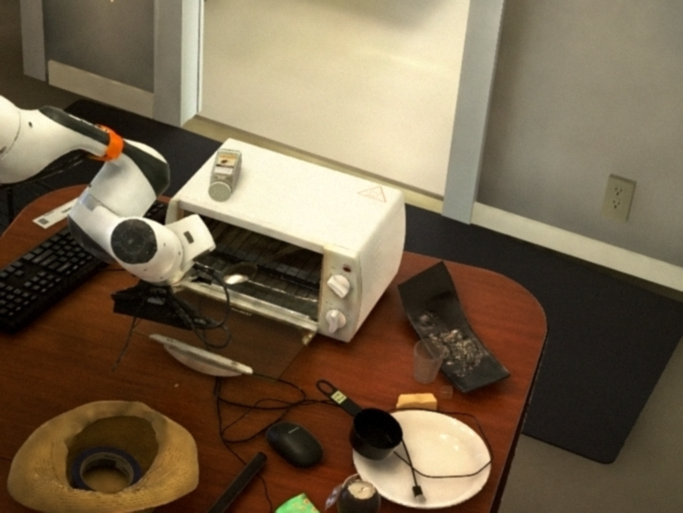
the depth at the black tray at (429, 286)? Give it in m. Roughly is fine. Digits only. 2.9
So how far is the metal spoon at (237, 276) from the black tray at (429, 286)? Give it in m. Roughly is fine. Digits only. 0.4
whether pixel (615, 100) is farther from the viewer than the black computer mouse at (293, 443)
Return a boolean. True
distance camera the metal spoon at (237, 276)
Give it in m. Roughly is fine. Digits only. 2.8
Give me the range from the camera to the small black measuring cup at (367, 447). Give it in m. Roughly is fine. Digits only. 2.5
